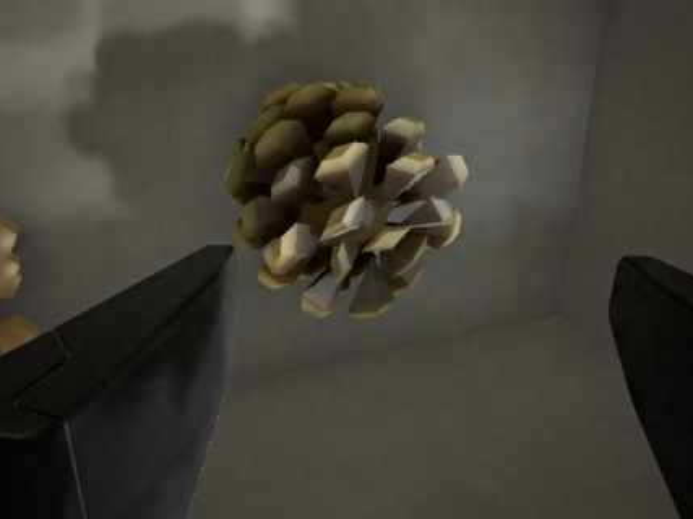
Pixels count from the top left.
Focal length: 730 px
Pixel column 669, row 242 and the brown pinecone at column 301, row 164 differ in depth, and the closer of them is the brown pinecone at column 301, row 164.
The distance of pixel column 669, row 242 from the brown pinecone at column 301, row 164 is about 10.2 centimetres.
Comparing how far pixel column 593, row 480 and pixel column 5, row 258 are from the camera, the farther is pixel column 593, row 480.
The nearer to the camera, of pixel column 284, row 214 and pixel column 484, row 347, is pixel column 284, row 214.
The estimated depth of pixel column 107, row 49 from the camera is 15.0 centimetres.
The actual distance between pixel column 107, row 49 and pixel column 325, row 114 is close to 4.7 centimetres.
